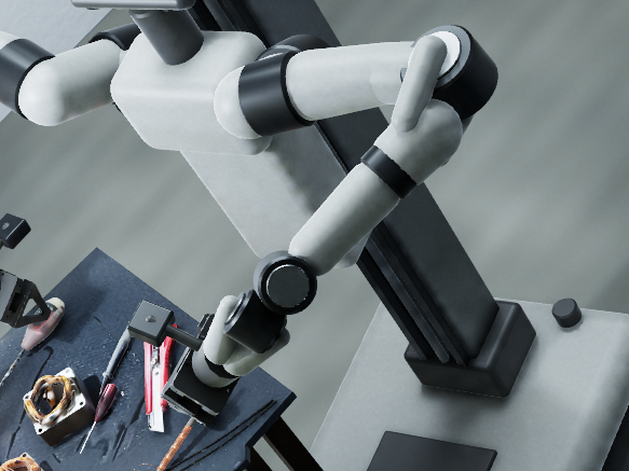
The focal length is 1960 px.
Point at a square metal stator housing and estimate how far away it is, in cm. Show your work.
Pixel: (45, 403)
Endpoints: (44, 376), (72, 433)
Span in the image = √((72 - 44)² + (433 - 376)²) = 64 px
Real span ≈ 8.9 cm
Depth = focal length × real span / span in the image = 1960 × 8.9 / 64 = 272.6 cm
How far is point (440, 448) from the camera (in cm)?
303.2
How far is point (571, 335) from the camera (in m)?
3.03
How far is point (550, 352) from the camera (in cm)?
303.5
